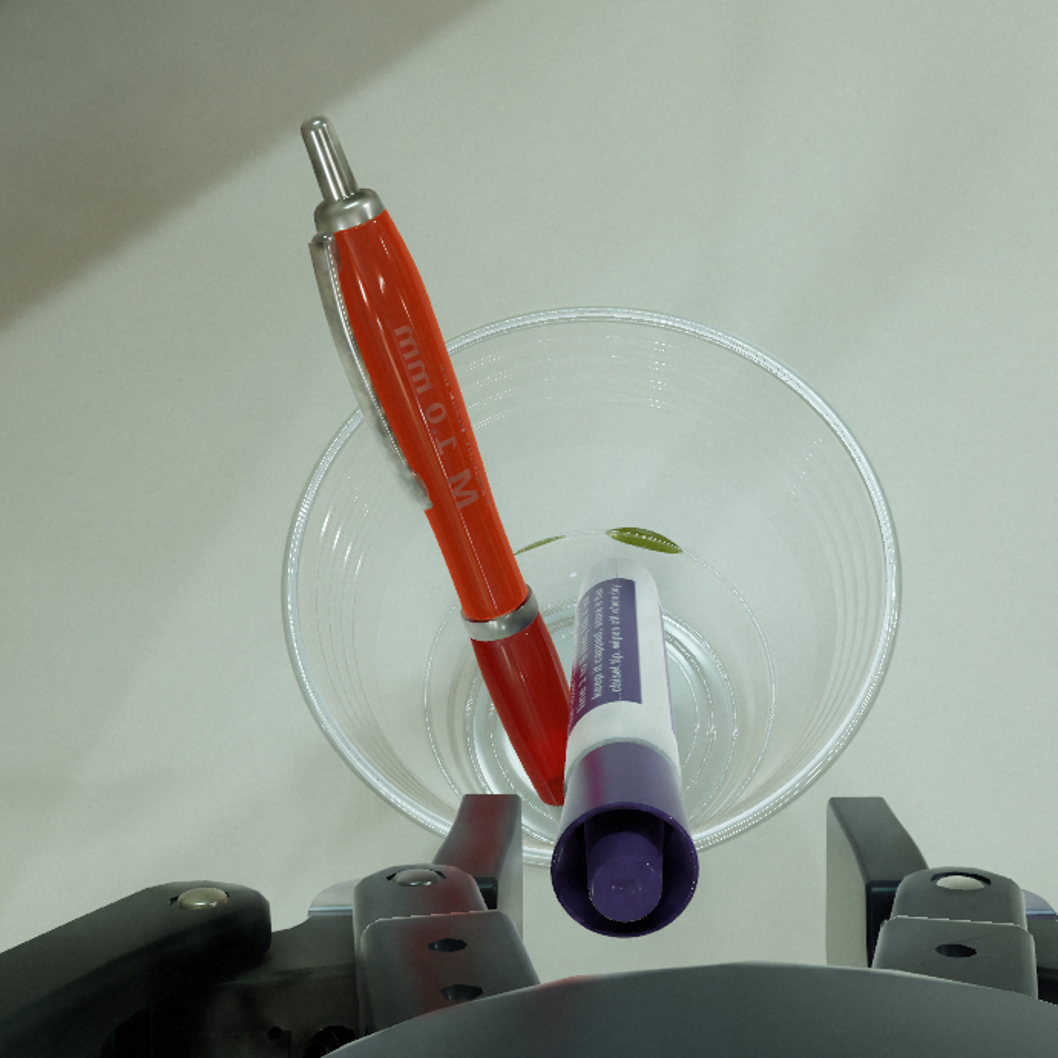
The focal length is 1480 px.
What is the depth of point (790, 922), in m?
0.275
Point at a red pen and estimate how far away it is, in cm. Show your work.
Position in the image: (362, 270)
Edges: (398, 484), (479, 455)
Apparent size = √((479 − 398)² + (484 − 455)²) = 86 px
True size ≈ 1.4 cm
Depth = focal length × true size / apparent size = 1480 × 1.4 / 86 = 24.1 cm
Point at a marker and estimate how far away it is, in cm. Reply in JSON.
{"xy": [640, 707], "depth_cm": 21.5}
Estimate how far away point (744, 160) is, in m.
0.357
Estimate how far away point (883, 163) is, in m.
0.357
